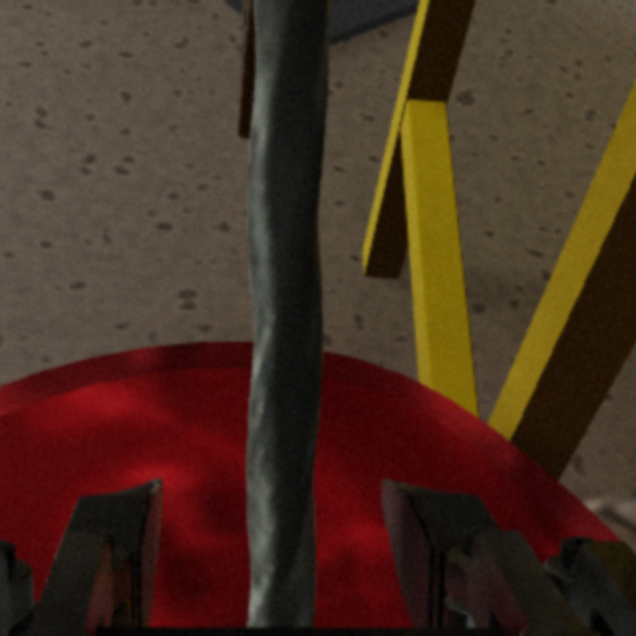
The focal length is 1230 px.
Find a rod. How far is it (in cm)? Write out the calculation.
Pixel: (283, 136)
Edges: (252, 313), (321, 314)
Span in pixels = sqrt((321 - 252)^2 + (314 - 313)^2) = 69 px
Actual span ≈ 1.3 cm
Distance from the camera = focal length * actual span / span in pixels = 1230 * 1.3 / 69 = 23.2 cm
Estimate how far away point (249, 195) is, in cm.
22.4
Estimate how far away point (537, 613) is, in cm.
13.2
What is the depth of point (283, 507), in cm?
23.3
